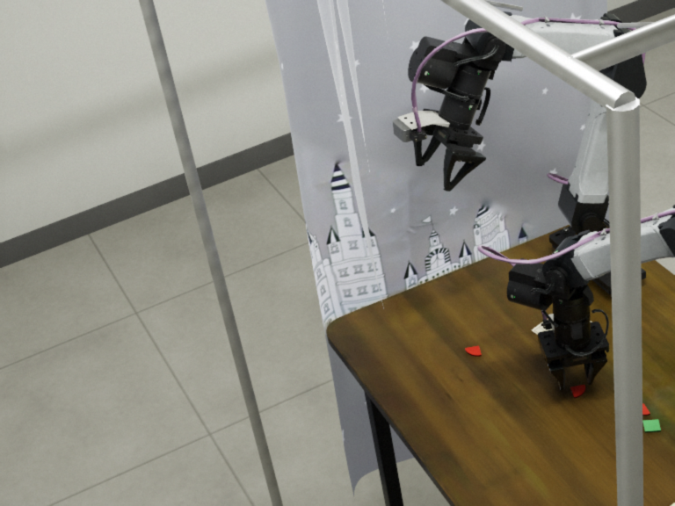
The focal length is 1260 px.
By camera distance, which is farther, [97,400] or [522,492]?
[97,400]

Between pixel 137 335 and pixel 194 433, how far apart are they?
47.5cm

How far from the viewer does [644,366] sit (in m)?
2.100

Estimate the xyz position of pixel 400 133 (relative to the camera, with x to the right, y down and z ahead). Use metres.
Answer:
(0.102, -0.193, 2.034)

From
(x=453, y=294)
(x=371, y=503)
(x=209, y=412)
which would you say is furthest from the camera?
(x=209, y=412)

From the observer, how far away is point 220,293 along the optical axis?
2.323m

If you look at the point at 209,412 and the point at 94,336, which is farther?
the point at 94,336

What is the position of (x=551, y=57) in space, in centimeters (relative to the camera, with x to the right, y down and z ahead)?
(14.7, -13.5, 86.6)

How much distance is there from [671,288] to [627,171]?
1477mm

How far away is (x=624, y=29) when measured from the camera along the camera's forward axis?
2.028 metres

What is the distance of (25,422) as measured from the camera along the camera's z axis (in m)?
3.350

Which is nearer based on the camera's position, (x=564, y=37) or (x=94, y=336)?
(x=564, y=37)

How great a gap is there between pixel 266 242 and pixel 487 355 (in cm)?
175.3

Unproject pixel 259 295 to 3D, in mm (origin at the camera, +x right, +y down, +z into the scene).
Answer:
(-225, 123, 3643)

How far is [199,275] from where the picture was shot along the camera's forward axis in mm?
3768

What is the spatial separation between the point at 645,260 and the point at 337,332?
670 millimetres

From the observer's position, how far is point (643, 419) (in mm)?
2004

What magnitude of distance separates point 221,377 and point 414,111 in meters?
1.564

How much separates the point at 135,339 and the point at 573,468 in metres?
1.876

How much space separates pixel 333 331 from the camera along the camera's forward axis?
2.296 m

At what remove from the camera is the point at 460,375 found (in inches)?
84.67

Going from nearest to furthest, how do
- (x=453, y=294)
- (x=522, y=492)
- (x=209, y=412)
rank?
1. (x=522, y=492)
2. (x=453, y=294)
3. (x=209, y=412)

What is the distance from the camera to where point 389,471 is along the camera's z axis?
97.22 inches
